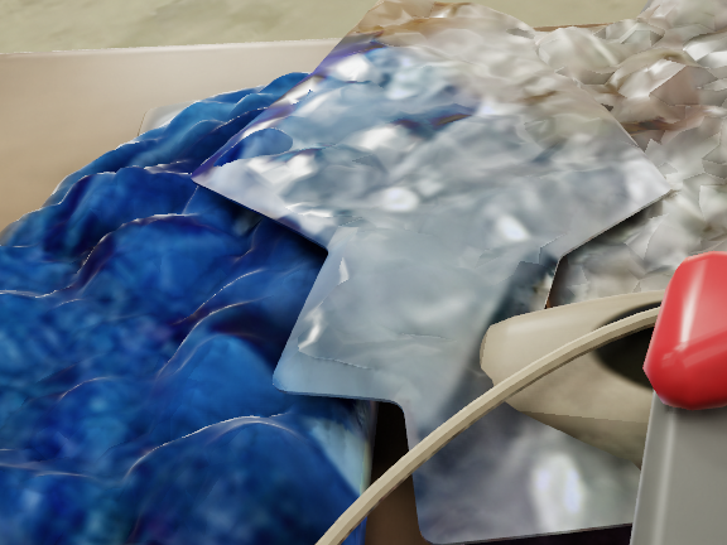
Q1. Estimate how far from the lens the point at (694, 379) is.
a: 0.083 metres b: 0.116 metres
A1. b

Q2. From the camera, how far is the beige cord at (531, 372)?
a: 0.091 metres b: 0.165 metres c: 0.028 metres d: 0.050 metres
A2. b

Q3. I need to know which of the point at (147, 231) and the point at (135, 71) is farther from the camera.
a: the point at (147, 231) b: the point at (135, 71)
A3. b

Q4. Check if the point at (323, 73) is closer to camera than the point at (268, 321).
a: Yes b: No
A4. b

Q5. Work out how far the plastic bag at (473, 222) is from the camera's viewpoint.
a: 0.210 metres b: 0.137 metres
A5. a

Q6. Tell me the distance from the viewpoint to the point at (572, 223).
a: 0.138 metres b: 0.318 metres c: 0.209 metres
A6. c

